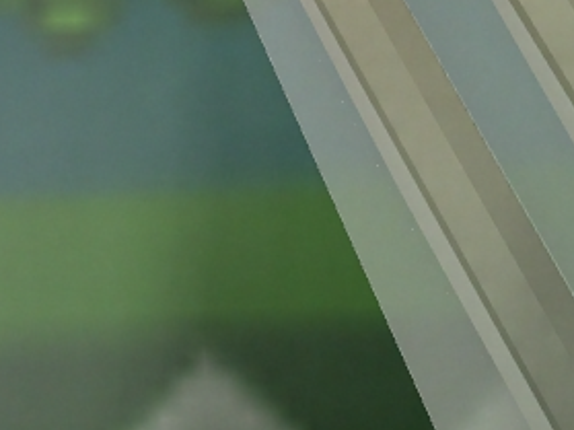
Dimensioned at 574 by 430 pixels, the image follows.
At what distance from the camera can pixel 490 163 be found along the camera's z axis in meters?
0.05

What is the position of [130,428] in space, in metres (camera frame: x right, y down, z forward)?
(-0.006, 0.008, 0.047)

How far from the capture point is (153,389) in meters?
0.05

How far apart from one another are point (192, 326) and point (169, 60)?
0.01 m

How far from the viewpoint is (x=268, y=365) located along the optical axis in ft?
0.16

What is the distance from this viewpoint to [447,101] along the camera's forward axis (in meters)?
0.05

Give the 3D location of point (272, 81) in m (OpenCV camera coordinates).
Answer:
(-0.001, -0.005, 0.051)

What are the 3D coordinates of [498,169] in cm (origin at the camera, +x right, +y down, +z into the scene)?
(0.8, -0.2, 4.9)

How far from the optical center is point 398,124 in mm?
49

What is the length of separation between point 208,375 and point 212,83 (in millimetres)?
12

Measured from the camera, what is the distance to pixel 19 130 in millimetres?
49

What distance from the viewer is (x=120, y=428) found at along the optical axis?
0.155 ft

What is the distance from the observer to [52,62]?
0.05m

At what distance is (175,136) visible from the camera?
0.05 metres
